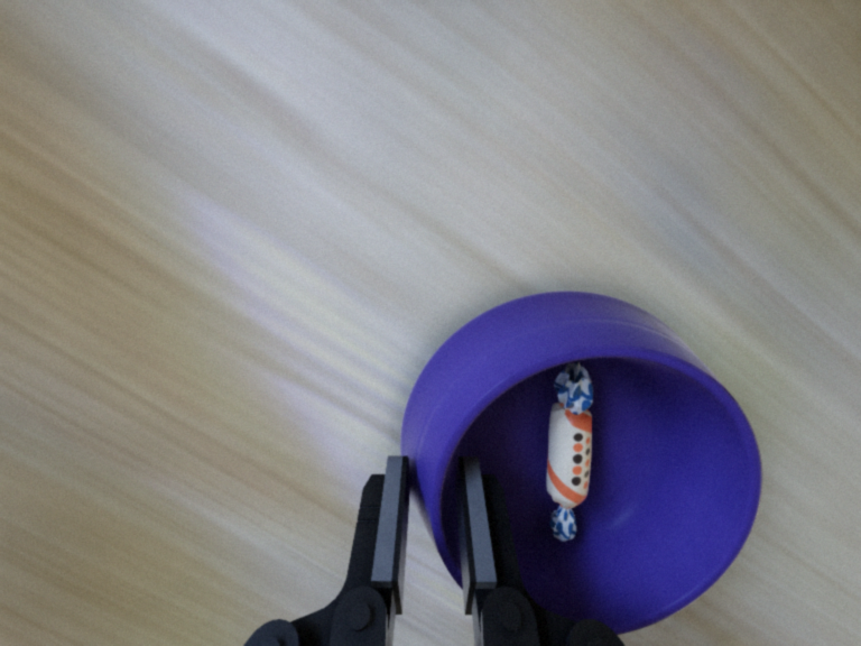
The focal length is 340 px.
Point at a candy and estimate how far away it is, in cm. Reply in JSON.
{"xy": [573, 421], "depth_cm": 11.6}
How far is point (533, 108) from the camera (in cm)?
11.9
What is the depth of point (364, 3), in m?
0.113
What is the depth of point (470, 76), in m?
0.117
